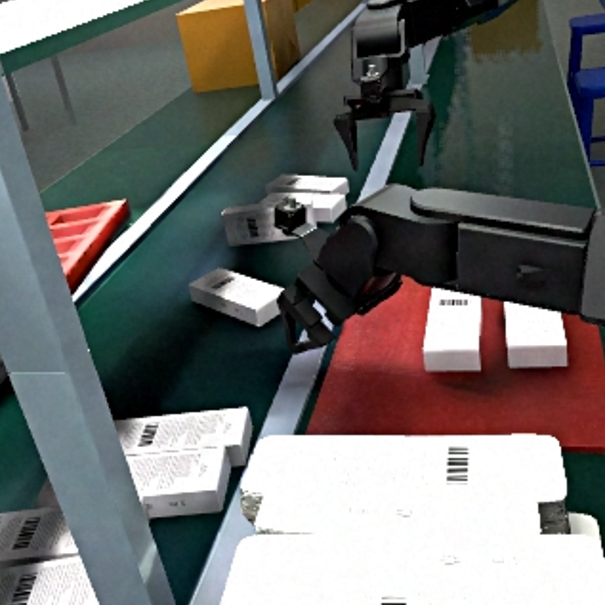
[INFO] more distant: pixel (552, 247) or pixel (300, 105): pixel (300, 105)
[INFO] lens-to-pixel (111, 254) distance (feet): 4.4
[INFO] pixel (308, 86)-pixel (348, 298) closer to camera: pixel (348, 298)
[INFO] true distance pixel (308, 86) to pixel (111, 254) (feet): 3.9
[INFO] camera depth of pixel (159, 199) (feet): 5.2
